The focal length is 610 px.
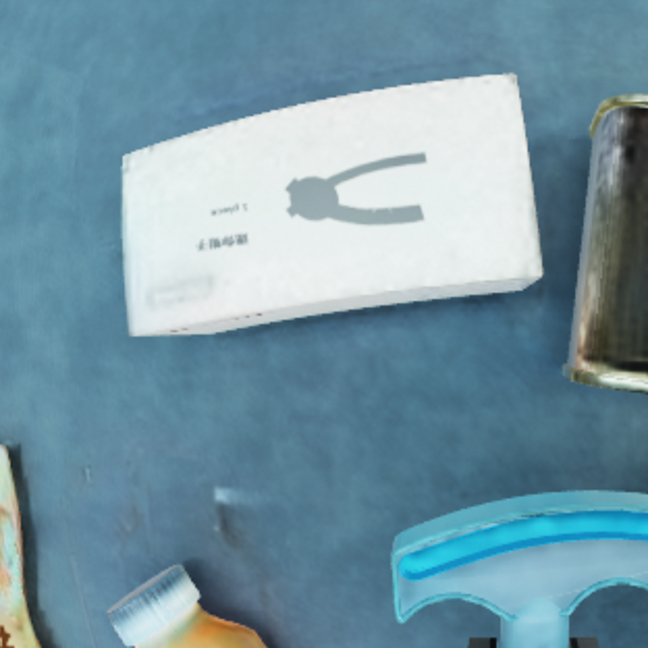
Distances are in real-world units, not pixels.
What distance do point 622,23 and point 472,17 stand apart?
0.058 metres

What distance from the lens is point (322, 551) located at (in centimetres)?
23.6

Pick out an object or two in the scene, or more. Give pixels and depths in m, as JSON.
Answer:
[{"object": "white box", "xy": [210, 252], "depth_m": 0.189}]

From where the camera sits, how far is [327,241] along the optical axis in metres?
0.178

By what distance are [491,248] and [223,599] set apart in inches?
7.41

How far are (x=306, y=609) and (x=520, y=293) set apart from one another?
0.510ft

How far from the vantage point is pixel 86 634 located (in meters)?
0.276

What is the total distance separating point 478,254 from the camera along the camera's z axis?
0.165m

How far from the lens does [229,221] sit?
18.7cm

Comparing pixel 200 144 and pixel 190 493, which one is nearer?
pixel 200 144

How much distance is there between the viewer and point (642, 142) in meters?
0.155

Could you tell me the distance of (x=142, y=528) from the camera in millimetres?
262

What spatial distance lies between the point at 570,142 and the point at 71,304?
220 millimetres

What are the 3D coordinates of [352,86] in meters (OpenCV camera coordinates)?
(0.006, -0.094, 0.234)

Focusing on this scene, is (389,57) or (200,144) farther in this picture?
(389,57)

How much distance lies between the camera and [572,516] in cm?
11.3

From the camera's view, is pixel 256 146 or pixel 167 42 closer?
pixel 256 146

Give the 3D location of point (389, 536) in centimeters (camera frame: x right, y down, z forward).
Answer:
(2.4, 8.3, 22.8)
